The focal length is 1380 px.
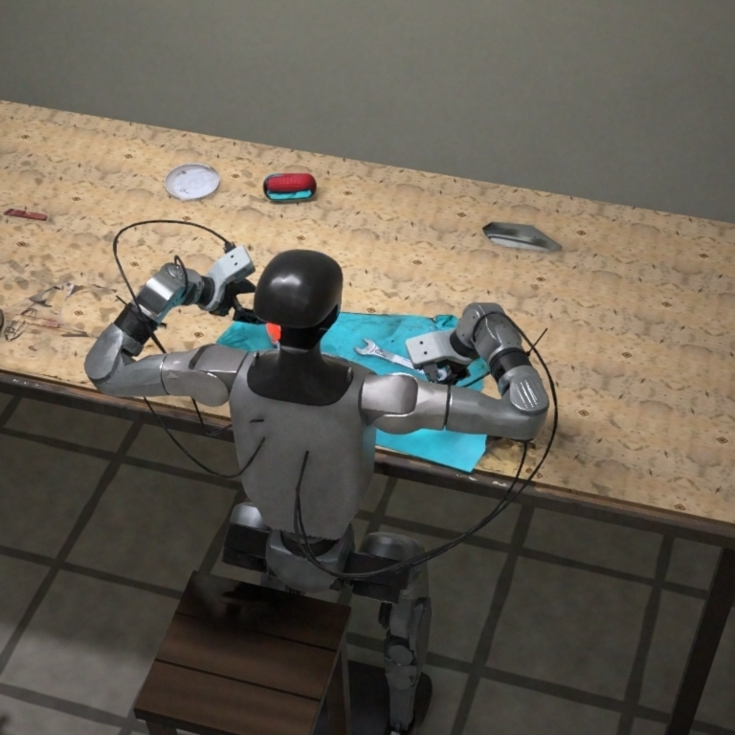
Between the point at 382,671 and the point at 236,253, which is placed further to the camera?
the point at 382,671

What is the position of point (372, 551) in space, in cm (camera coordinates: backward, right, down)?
(-228.0, 0.9, 30.5)

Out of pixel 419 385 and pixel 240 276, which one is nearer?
pixel 419 385

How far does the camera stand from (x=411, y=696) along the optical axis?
269.2 centimetres

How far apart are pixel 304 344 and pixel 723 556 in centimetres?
81.1

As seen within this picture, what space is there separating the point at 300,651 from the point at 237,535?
243 millimetres

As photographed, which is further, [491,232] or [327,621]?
[491,232]

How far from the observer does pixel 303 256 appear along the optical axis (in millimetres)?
1900

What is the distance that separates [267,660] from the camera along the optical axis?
2377mm

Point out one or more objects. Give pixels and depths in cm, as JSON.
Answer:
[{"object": "silver open end wrench", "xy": [385, 354], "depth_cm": 240.2}, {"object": "red capsule", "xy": [277, 185], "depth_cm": 264.5}, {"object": "wooden stool", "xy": [210, 651], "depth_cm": 239.1}, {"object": "white lid", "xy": [184, 186], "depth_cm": 271.3}]

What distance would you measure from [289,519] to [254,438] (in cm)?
17.2

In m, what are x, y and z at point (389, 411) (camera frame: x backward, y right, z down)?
(-1.976, 0.032, 0.062)

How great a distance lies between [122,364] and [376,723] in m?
1.08

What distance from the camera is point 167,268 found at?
2.19 metres

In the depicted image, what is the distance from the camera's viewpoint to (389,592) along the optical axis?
7.448 feet

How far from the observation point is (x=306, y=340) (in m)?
1.97

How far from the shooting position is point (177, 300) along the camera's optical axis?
7.202 feet

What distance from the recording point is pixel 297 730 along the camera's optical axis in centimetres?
228.9
